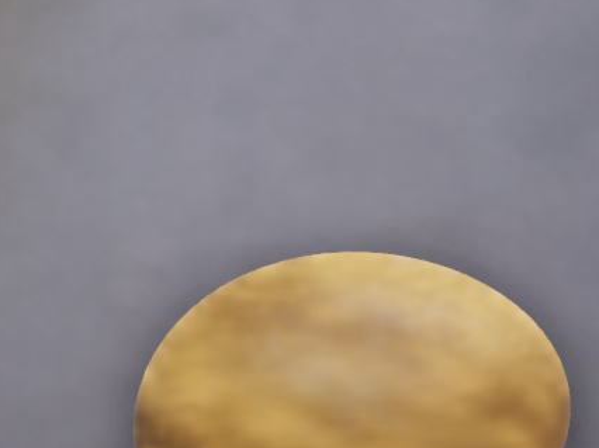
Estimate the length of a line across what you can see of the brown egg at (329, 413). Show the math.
Real size ≈ 5.3 cm
Edge pixels: (133, 413), (570, 413)
Apparent size = 570 − 133 = 437 px
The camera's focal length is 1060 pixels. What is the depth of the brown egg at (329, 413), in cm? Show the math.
Distance from the camera = focal length × real size / apparent size = 1060 × 5.3 / 437 = 12.9 cm
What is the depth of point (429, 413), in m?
0.119
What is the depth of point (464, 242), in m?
0.173
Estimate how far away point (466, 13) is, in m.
0.192
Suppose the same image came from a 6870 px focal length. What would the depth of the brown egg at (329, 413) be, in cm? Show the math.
Distance from the camera = focal length × real size / apparent size = 6870 × 5.3 / 437 = 83.3 cm
